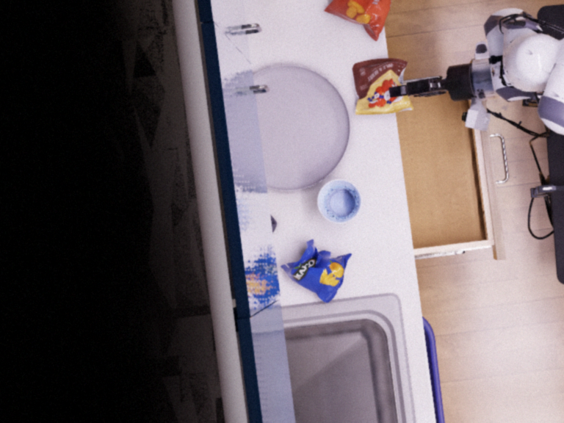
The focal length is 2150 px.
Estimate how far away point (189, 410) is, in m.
3.122
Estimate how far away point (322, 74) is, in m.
4.516
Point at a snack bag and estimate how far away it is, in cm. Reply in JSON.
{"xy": [388, 74], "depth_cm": 446.4}
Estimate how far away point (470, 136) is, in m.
4.648
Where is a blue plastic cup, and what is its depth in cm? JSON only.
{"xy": [346, 199], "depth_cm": 450.9}
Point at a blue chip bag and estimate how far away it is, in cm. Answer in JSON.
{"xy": [315, 270], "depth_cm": 444.5}
